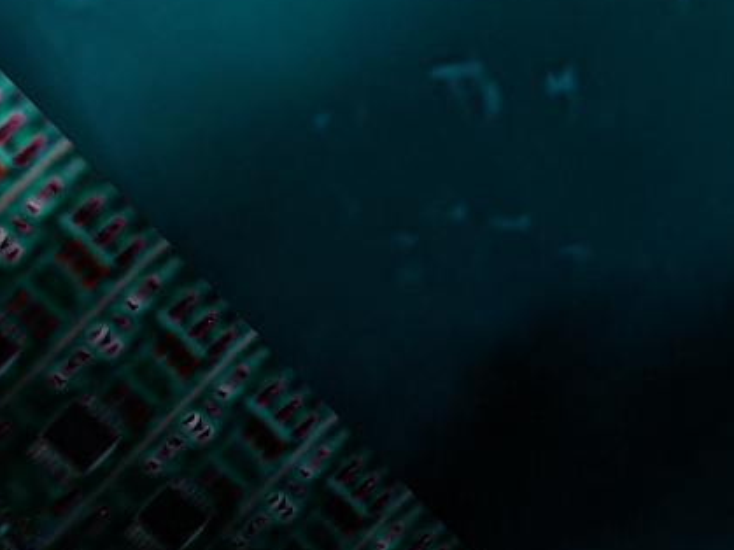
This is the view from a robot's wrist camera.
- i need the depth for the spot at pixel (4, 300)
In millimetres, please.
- It's about 110 millimetres away.
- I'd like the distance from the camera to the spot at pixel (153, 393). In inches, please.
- About 5 inches from the camera.
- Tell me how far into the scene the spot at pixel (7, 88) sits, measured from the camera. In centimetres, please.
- Approximately 11 centimetres.
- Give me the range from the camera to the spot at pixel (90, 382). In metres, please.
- Roughly 0.11 metres from the viewpoint.
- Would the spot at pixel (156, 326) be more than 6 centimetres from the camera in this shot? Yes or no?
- Yes
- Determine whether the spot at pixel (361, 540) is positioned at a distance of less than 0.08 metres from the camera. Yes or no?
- No
